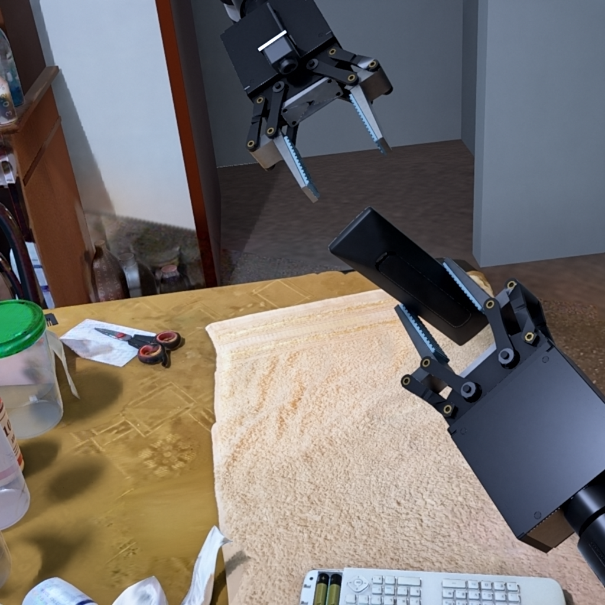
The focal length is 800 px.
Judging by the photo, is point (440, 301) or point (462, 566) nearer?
point (440, 301)

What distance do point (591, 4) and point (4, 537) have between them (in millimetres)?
2158

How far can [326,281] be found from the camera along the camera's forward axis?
113.5 centimetres

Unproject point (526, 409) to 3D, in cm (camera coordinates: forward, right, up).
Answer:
(51.3, 14.4, -6.9)

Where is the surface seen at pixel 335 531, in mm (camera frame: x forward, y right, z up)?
(734, 31, -211)

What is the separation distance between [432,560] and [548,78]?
199.9 cm

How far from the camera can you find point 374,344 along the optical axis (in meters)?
0.985

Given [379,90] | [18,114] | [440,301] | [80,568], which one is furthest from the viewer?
[18,114]

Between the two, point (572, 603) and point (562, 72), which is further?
point (562, 72)

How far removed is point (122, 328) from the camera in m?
1.072

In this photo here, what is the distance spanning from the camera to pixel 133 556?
73.6 cm

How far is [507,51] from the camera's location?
2.323 m

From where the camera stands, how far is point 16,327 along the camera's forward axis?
0.839 metres

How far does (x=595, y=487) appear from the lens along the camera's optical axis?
46.6 centimetres

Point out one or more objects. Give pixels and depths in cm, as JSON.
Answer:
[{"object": "long black slab", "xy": [357, 251], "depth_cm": 57.5}, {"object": "crumpled white strip", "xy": [206, 564], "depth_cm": 68.9}, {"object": "white paper", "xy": [81, 337], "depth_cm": 105.7}, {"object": "scissors", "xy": [155, 345], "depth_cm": 101.4}, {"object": "long black bar", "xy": [413, 278], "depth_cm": 60.3}]

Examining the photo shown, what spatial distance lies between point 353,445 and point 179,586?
0.230 m

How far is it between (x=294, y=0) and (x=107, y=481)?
50.9 centimetres

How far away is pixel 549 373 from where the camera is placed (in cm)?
51.3
